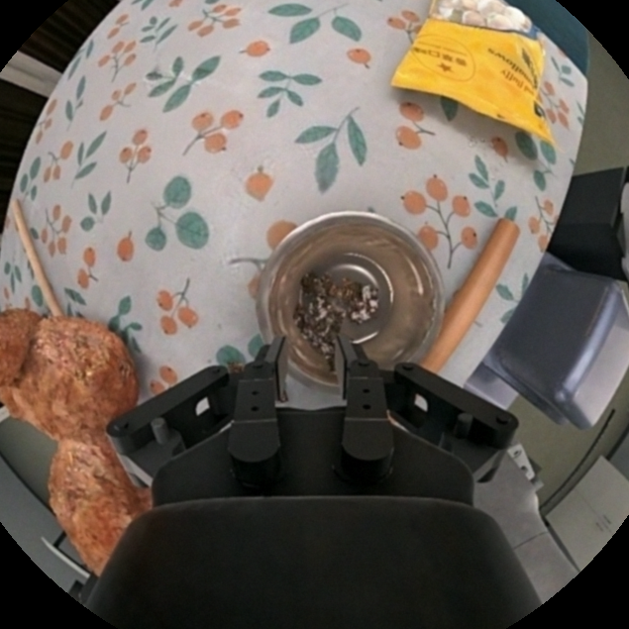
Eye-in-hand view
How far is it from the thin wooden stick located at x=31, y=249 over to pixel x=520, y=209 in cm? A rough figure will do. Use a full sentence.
The estimated distance from pixel x=520, y=209 to the thin wooden stick located at x=31, y=249 is 60 cm.
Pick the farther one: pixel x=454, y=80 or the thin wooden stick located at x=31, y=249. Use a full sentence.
Comparing pixel x=454, y=80 with the thin wooden stick located at x=31, y=249, the object at greater depth is the thin wooden stick located at x=31, y=249.
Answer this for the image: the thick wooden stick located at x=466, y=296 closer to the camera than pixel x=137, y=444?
No
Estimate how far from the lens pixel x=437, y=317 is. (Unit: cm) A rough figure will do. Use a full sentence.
The picture puts pixel x=437, y=317 at a depth of 18 cm.
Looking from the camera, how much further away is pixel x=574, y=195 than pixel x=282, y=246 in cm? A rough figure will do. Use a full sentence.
The extra depth of pixel x=574, y=195 over pixel x=282, y=246 is 11 cm.
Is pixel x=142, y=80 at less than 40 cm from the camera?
Yes
